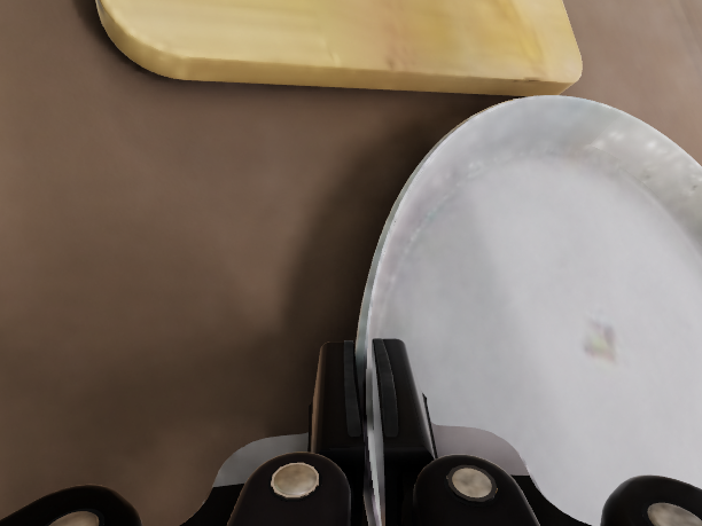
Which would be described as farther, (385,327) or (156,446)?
(385,327)

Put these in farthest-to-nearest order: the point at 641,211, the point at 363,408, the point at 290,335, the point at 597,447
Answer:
the point at 641,211, the point at 597,447, the point at 290,335, the point at 363,408

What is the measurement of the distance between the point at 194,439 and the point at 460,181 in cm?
9.9

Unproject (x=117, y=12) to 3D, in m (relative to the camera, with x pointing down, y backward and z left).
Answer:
(-0.051, -0.085, 0.048)

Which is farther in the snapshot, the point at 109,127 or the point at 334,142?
the point at 334,142

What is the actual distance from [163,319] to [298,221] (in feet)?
0.13

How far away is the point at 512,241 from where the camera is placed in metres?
0.13

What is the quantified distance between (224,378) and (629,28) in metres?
0.24

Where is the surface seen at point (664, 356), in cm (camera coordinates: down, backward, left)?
(3.3, -14.4, -10.9)

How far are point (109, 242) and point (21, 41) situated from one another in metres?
0.05

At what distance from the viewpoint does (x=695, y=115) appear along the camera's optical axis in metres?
0.21

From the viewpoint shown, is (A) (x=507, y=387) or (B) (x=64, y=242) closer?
(B) (x=64, y=242)

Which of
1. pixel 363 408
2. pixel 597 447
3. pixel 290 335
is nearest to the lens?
pixel 363 408

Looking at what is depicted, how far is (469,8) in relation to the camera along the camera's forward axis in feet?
0.44

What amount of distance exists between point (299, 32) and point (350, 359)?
3.17 inches

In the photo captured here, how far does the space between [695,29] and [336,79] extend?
9.94 inches

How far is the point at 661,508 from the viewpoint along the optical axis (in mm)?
41

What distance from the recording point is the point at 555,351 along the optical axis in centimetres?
12.6

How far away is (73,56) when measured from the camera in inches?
3.57

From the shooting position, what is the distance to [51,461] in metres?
0.07

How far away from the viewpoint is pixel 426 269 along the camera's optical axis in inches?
4.52

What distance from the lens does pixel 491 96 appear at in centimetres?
14.7

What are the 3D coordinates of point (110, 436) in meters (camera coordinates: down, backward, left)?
(0.033, -0.079, 0.045)
